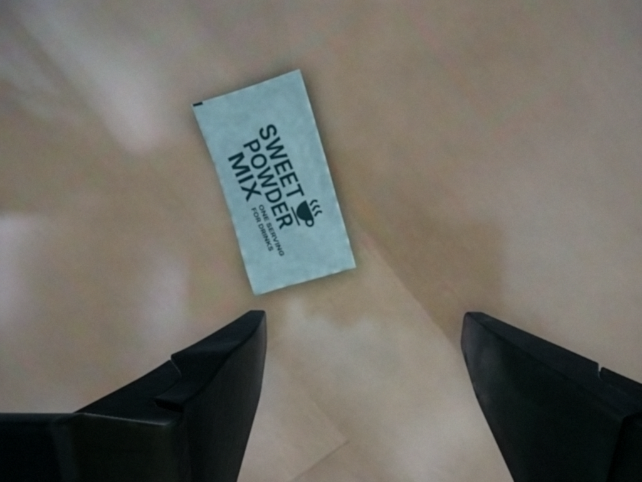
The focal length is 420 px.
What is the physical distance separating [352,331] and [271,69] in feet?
0.278

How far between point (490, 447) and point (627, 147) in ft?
0.345

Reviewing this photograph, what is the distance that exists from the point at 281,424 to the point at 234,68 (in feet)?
0.376

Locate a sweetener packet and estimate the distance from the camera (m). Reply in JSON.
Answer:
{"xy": [266, 195], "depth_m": 0.126}

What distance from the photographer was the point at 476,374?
0.097 meters

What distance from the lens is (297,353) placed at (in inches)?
5.37

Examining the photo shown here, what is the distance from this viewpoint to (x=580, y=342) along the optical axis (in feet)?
0.443

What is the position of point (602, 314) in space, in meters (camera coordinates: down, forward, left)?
(0.024, 0.134, -0.090)

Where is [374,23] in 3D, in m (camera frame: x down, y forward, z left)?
(-0.063, 0.122, -0.016)

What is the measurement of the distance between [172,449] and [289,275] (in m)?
0.079

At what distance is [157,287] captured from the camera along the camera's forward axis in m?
0.133

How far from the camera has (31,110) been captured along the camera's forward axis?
126 millimetres

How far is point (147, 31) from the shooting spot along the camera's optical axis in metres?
0.123

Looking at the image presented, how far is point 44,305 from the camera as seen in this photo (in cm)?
13.5

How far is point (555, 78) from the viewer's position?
0.123 m
